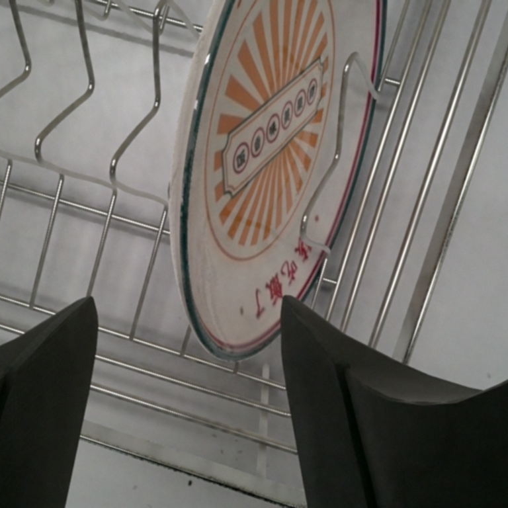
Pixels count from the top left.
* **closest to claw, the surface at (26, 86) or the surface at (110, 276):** The surface at (110, 276).
